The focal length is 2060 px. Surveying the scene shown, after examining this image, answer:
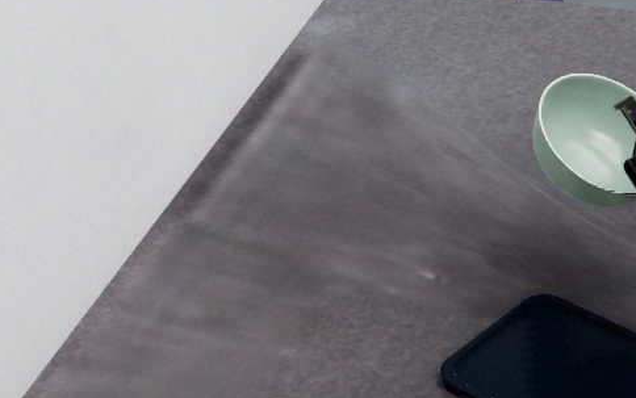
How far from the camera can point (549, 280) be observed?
1975mm

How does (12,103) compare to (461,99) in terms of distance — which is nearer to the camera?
(12,103)

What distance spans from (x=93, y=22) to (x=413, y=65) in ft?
1.660

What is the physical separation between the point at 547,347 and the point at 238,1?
1.912 ft

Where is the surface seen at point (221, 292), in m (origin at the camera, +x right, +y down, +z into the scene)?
(-0.094, 0.091, 2.003)

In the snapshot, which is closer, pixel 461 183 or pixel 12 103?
pixel 12 103

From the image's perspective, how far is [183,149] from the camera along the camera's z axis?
2.163 meters

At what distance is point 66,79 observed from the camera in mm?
1899

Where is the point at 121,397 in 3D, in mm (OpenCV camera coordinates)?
(-179, 181, 1884)

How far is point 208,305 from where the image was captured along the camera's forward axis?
6.519ft

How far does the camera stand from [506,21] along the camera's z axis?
2.390 meters

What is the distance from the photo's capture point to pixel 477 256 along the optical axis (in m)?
2.016

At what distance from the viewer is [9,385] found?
1.888 m

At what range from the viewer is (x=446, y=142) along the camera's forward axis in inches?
86.17

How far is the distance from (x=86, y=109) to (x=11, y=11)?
0.600 feet

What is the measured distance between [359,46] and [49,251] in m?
0.584
